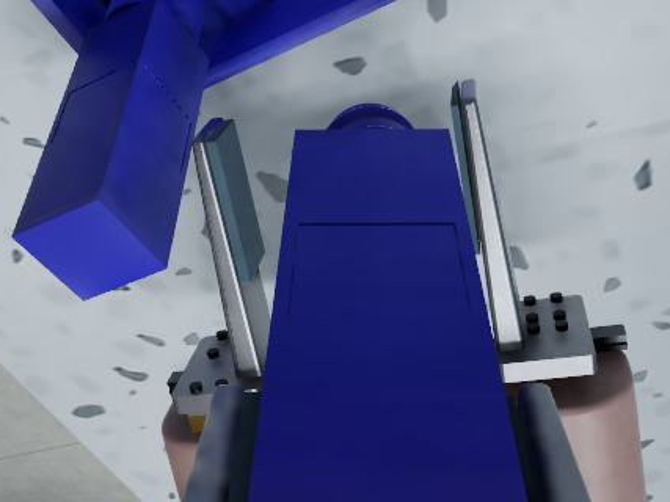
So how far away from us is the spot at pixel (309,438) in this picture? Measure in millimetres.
Approximately 110mm.
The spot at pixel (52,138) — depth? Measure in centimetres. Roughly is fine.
29cm.
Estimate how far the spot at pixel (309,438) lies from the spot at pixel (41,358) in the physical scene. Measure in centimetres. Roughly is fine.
Just about 43cm.
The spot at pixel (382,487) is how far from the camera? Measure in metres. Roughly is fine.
The spot at pixel (382,487) sits about 0.10m away.
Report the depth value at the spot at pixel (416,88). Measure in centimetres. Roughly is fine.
That's 38cm.
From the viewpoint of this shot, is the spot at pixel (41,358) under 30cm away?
no
